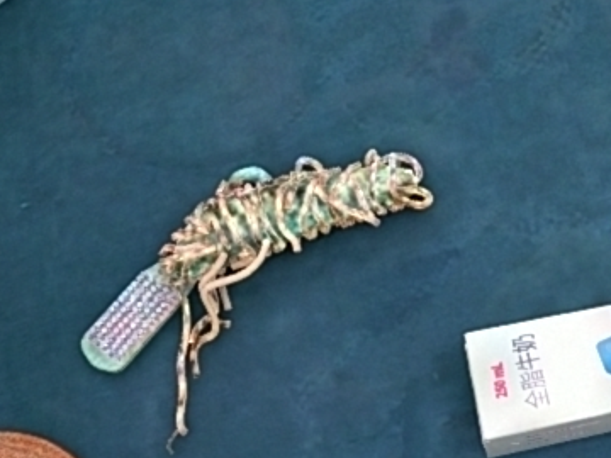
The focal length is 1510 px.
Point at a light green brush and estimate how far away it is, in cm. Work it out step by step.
Pixel: (111, 335)
Opposite edges: (115, 301), (153, 335)
Span in pixels = √((153 − 115)² + (335 − 301)²) = 51 px
Physical span ≈ 3.2 cm
Distance = focal length × physical span / span in pixels = 1510 × 3.2 / 51 = 94.7 cm
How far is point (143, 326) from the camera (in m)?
0.94
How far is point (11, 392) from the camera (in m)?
0.94
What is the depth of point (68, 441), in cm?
92.6
